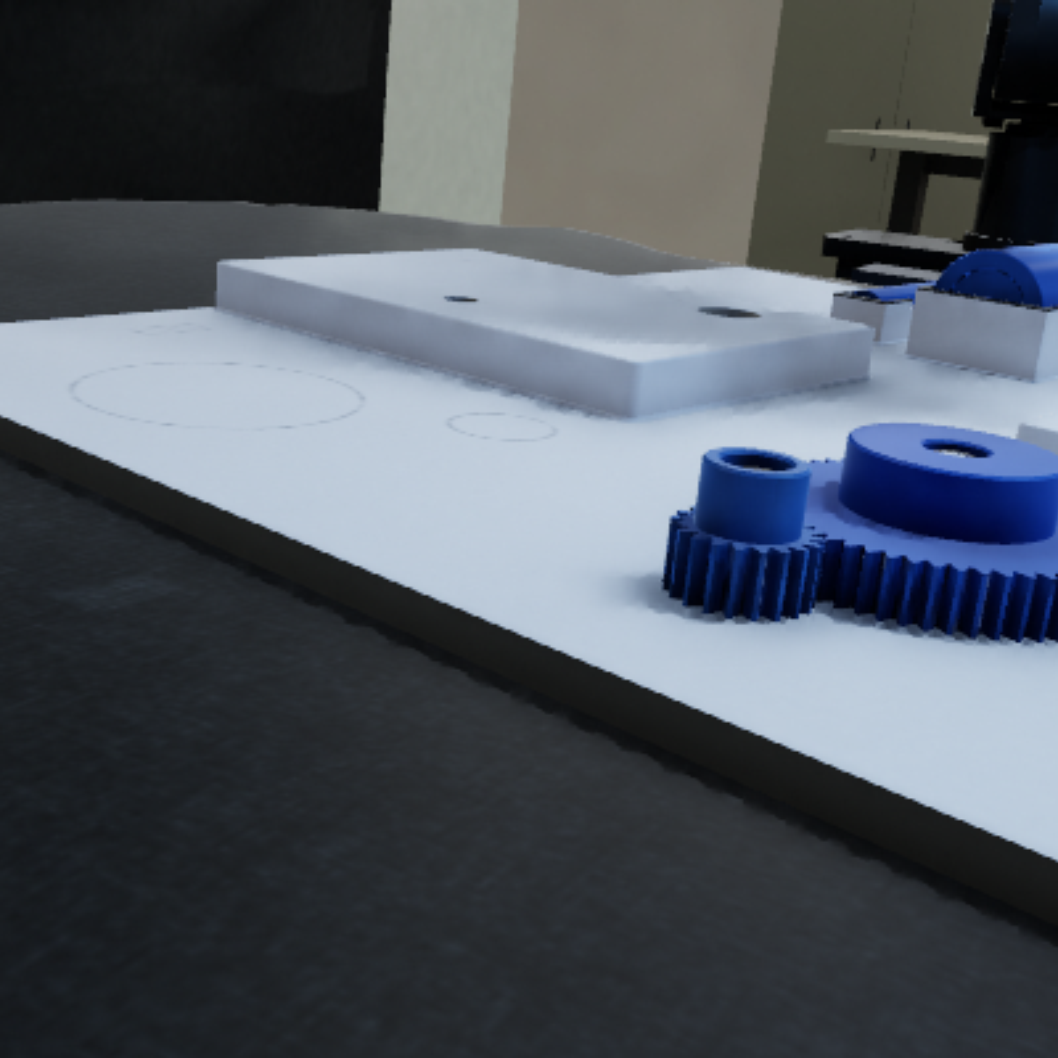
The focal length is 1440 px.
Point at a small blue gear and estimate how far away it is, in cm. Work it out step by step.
Pixel: (755, 525)
Edges: (669, 524), (825, 543)
Apparent span = √((825 − 669)² + (543 − 524)²) = 157 px
Real span ≈ 2.2 cm
Distance from the camera = focal length × real span / apparent span = 1440 × 2.2 / 157 = 20.2 cm
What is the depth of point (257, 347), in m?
0.362
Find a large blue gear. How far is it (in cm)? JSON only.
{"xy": [890, 480], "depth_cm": 21.7}
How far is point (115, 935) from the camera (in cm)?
13.2
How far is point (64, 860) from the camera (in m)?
0.143
